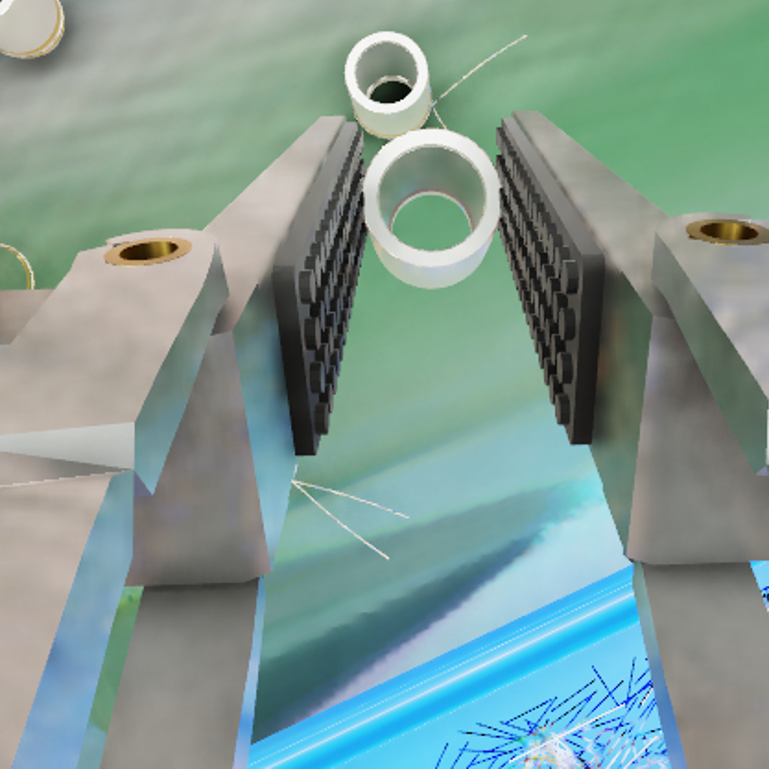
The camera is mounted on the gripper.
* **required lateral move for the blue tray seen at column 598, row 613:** right
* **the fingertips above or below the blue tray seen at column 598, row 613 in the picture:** above
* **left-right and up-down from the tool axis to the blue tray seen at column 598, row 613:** 4.5 cm to the right, 12.3 cm down
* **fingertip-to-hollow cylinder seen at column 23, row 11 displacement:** 12.3 cm to the left, 2.3 cm up, 11.7 cm forward
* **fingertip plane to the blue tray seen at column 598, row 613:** 1.4 cm
